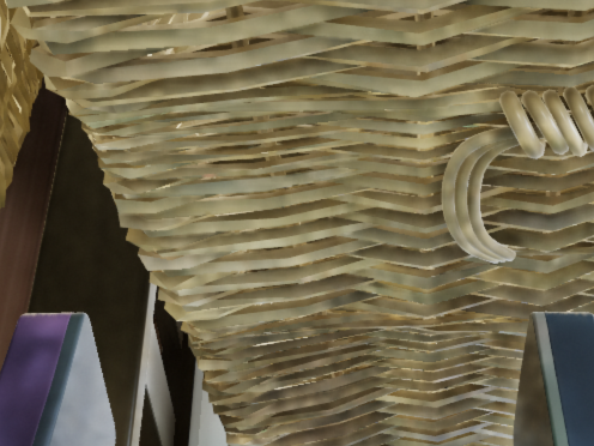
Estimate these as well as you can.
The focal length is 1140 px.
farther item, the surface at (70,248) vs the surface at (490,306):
The surface at (70,248).
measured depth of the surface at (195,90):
37.2 cm.
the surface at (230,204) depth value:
42.9 cm.
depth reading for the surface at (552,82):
36.0 cm.
